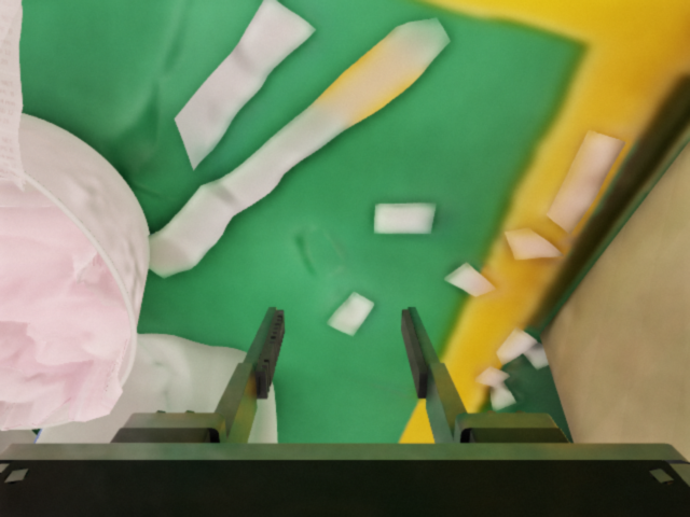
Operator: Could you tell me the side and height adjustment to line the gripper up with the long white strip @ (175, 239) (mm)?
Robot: left: 105 mm, up: 18 mm
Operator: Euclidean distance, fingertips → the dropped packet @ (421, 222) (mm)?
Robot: 102 mm
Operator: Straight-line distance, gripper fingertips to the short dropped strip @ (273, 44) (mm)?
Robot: 146 mm
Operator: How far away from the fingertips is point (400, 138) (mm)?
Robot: 115 mm
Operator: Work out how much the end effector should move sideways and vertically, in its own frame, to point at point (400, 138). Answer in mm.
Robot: right: 34 mm, up: 79 mm
